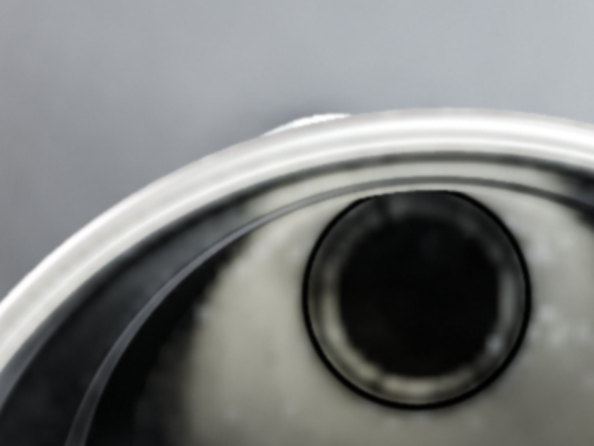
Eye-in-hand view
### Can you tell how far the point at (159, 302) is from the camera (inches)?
2.7

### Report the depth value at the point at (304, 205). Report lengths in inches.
2.6

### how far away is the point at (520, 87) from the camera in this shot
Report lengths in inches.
12.3

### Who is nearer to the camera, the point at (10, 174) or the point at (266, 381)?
point at (266, 381)

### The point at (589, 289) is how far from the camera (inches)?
6.1

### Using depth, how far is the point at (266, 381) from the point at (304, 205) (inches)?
5.4

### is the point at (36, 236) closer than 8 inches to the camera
no

